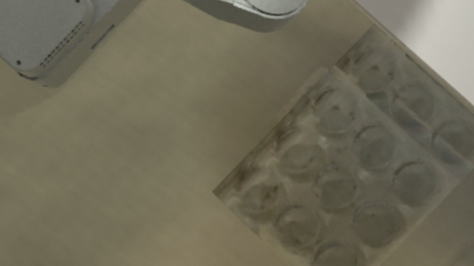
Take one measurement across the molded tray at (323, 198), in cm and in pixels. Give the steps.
Real size ≈ 50.7 cm
Edge pixels: (274, 251), (437, 81)
Size in the image = √((437 − 274)² + (251 − 81)²) = 236 px
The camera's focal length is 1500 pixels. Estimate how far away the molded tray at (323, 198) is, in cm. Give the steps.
Distance from the camera = focal length × real size ÷ size in the image = 1500 × 50.7 ÷ 236 = 322.2 cm
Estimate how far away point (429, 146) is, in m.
3.220
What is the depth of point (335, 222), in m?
3.229
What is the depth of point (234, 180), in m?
3.287
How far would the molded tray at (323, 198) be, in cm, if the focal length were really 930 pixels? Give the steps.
Distance from the camera = focal length × real size ÷ size in the image = 930 × 50.7 ÷ 236 = 199.8 cm
